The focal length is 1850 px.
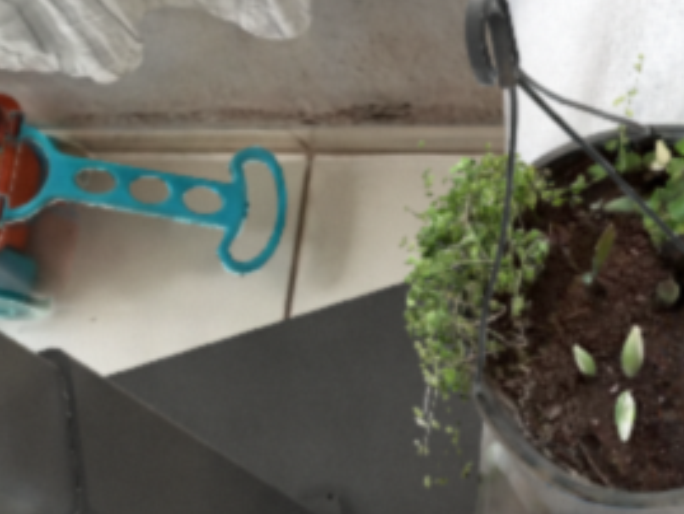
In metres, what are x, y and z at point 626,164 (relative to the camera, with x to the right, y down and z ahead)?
(0.188, -0.061, 1.219)

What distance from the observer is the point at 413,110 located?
2197 mm

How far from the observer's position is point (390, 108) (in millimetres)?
2198

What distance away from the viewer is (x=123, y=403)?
1429 mm

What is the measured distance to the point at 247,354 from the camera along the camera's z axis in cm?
196.5

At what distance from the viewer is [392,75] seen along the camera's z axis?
6.910 feet

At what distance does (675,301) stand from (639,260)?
0.123ft

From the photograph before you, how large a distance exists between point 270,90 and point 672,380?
3.596 feet

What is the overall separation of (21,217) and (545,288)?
1080 millimetres

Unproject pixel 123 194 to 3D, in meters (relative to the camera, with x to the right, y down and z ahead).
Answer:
(-0.261, -0.074, 2.205)

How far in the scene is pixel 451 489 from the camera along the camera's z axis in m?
1.842

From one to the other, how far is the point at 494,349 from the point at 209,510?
1.343 feet

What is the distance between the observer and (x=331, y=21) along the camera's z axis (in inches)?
78.37

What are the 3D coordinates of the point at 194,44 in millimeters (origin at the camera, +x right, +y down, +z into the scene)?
(-168, -241, 2094)

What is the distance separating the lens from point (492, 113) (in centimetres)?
217.5

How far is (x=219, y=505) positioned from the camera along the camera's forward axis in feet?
5.156
